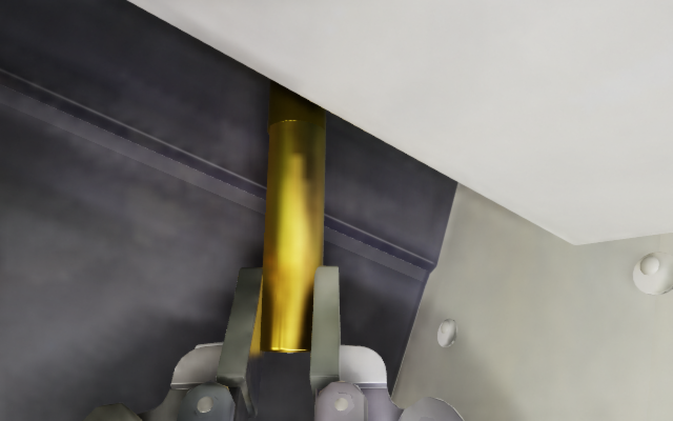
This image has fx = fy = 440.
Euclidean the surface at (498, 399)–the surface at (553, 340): 27 mm
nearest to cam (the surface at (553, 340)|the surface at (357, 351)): The surface at (357, 351)
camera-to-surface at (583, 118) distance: 69 mm
